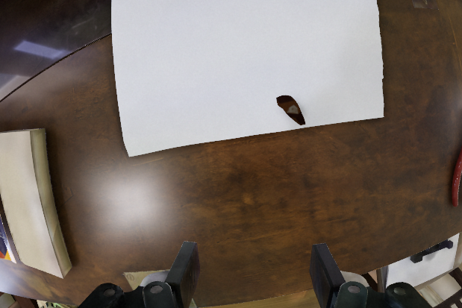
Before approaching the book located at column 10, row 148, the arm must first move 29.2 centimeters left and 5.3 centimeters up.
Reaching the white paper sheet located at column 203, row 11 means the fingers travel 4.7 centimeters left, 17.3 centimeters up and 10.1 centimeters forward.
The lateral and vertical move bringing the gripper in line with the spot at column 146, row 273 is 12.9 centimeters left and 10.6 centimeters down.
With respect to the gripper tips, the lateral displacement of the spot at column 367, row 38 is 11.1 centimeters right.
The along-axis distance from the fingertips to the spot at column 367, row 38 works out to 10.3 centimeters.
